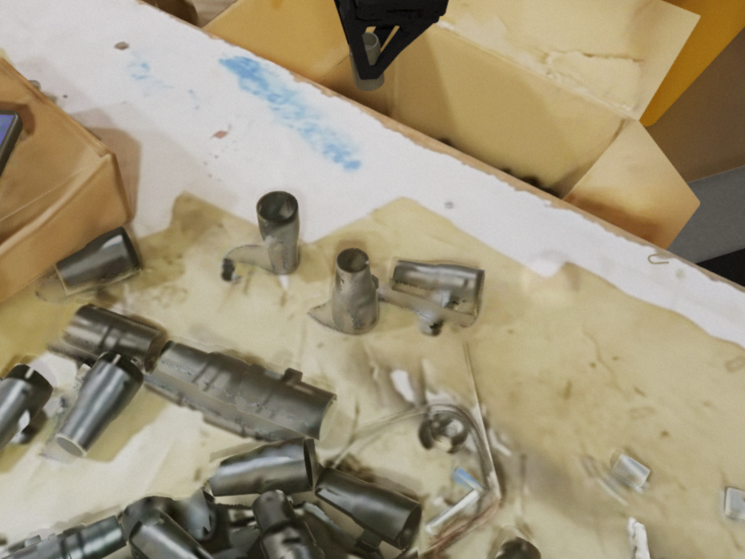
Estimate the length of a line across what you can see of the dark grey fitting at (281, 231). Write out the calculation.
True span ~ 2.1 cm
Edges: (261, 234), (299, 229)
Span in the image = sqrt((299 - 261)**2 + (234 - 229)**2) = 38 px
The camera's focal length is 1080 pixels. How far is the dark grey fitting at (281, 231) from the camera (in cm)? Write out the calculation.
Distance from the camera = focal length * true span / span in the image = 1080 * 2.1 / 38 = 59.7 cm
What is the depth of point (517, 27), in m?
1.125
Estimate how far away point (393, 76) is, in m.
1.223
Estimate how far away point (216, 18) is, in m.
1.009
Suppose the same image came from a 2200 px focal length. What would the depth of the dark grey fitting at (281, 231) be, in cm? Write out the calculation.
Distance from the camera = focal length * true span / span in the image = 2200 * 2.1 / 38 = 121.6 cm
